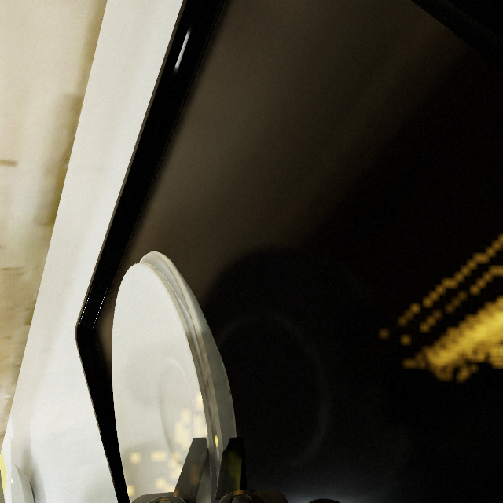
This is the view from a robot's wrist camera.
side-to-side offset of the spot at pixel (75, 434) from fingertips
Left: 0.196 meters.
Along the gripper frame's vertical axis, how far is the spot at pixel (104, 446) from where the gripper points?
Down: 0.095 meters.
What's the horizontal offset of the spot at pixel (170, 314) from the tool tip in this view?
Left: 0.028 meters.
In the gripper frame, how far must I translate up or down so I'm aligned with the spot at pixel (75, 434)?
Down: 0.141 meters.
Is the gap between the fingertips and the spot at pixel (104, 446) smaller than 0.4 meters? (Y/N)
Y.
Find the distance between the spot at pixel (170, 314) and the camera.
0.199 meters.
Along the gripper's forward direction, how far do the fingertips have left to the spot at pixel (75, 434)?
0.336 meters.
